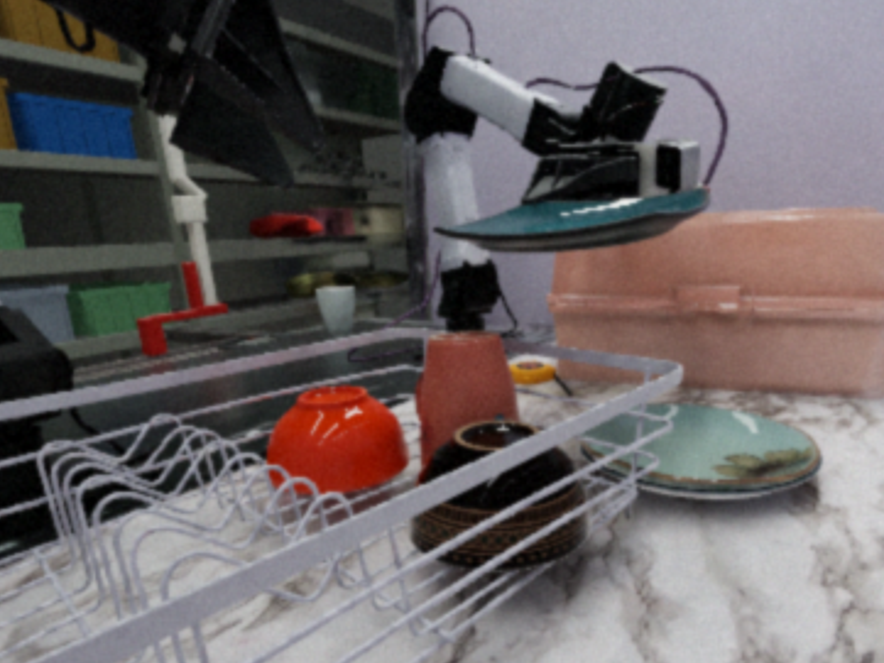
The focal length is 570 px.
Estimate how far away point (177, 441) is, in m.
0.61
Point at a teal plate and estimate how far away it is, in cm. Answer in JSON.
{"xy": [652, 216], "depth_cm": 34.5}
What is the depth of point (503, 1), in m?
1.07
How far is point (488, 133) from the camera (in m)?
1.15
